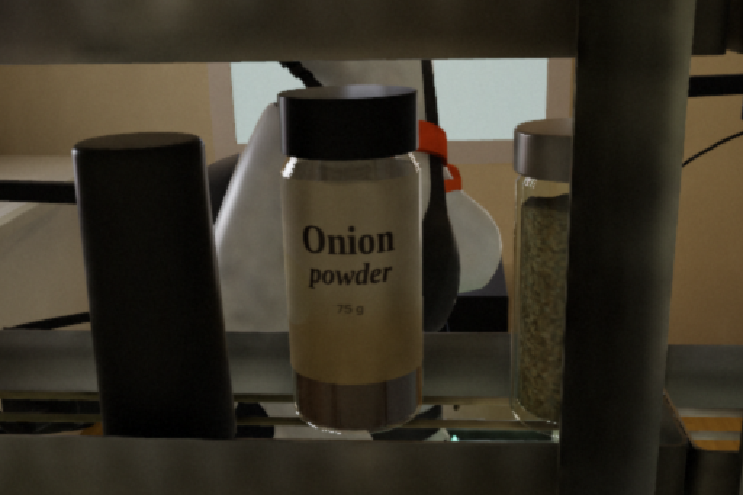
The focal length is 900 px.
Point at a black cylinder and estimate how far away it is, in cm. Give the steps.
Position in the image: (153, 398)
Opposite edges: (96, 377), (229, 362)
Span in the image = √((229 - 96)² + (377 - 362)²) = 134 px
True span ≈ 3.8 cm
Distance from the camera = focal length · true span / span in the image = 900 · 3.8 / 134 = 25.5 cm
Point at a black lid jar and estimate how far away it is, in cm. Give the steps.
Position in the image: (356, 243)
Opposite edges: (349, 161), (359, 433)
Span in the image = √((359 - 349)² + (433 - 161)²) = 272 px
True span ≈ 8.4 cm
Distance from the camera = focal length · true span / span in the image = 900 · 8.4 / 272 = 27.8 cm
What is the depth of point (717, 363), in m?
0.312
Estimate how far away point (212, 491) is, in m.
0.249
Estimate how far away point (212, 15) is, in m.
0.208
